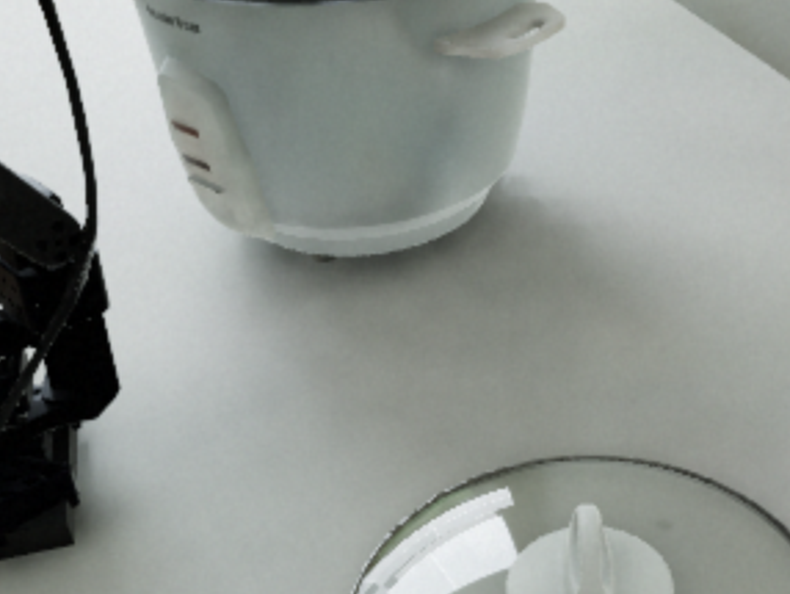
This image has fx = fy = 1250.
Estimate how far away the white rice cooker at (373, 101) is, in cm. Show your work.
True size ≈ 19.1 cm
Endpoints: (163, 108), (527, 96)
Apparent size = √((527 − 163)² + (108 − 96)²) = 364 px
Distance from the camera = focal length × true size / apparent size = 1250 × 19.1 / 364 = 65.6 cm
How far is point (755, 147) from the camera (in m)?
0.817
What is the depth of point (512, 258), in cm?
71.8
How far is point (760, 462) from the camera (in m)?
0.569
